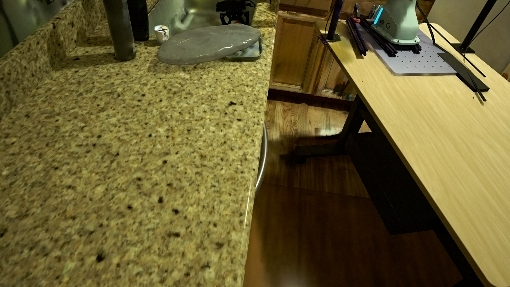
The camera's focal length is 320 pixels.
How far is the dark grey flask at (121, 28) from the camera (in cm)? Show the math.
Actual size ≈ 6.2 cm
Edges: (110, 31), (131, 27)
Size in the image = √((131 − 110)² + (31 − 27)²) = 21 px
Distance from the camera = focal length × actual size ÷ size in the image = 320 × 6.2 ÷ 21 = 94.5 cm
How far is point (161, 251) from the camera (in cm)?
59.1
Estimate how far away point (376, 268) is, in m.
1.579
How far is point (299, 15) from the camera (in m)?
1.935
